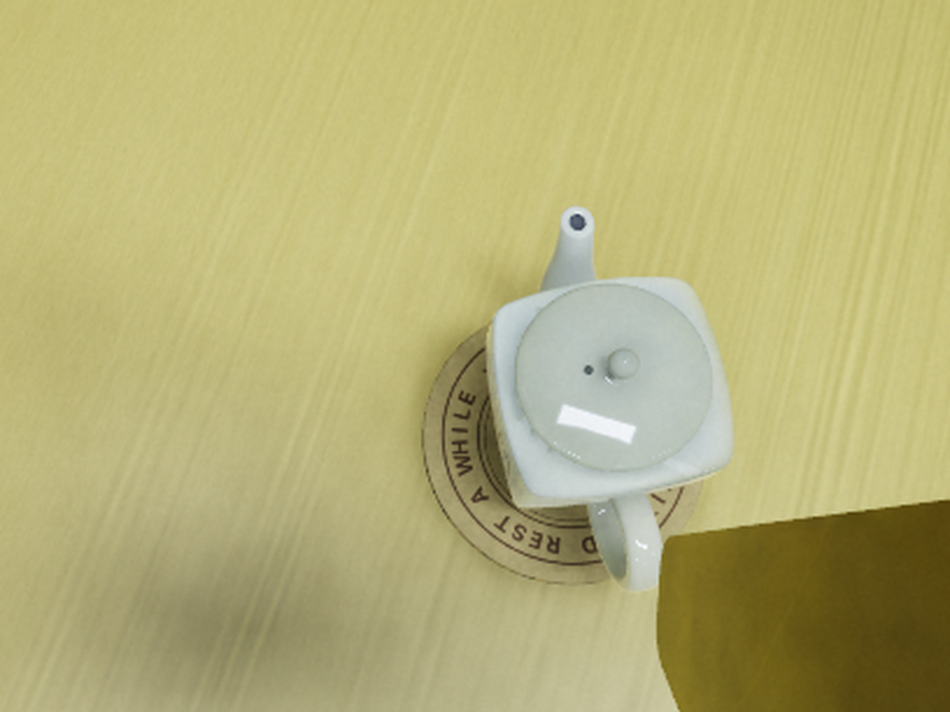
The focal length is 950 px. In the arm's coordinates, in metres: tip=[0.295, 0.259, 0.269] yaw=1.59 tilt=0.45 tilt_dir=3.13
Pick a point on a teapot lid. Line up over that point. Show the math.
Teapot lid: at (599, 364)
Where the gripper would land: (323, 637)
Offset right in the picture ≈ 0.075 m
Offset up in the picture ≈ 0.068 m
Picture right, in the arm's axes = (cos(yaw), sin(yaw)) = (cos(1.59), sin(1.59)) = (-0.019, 1.000)
Picture up, in the arm's axes = (-sin(yaw), cos(yaw)) = (-1.000, -0.019)
Move = offset right * picture right + offset up * picture up = 0.075 * (-0.019, 1.000) + 0.068 * (-1.000, -0.019) = (-0.069, 0.074) m
Goal = tip + move = (0.295, 0.259) + (-0.069, 0.074) = (0.226, 0.333) m
Distance to move = sqrt((-0.069)^2 + 0.074^2) = 0.101 m
Lined up already (within 0.02 m)? 0.101 >= 0.02, so no
